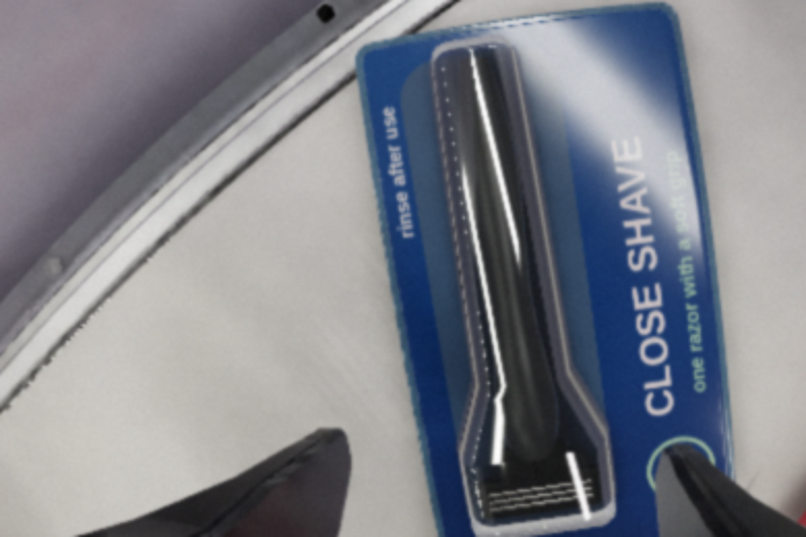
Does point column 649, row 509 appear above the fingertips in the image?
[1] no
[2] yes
1
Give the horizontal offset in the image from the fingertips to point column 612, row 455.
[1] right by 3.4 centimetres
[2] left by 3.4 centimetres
1
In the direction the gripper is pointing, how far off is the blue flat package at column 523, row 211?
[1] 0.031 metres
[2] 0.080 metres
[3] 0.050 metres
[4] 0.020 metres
2
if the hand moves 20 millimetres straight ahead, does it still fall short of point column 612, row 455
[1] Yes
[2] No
1
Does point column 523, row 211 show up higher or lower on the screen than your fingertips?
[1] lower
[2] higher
2
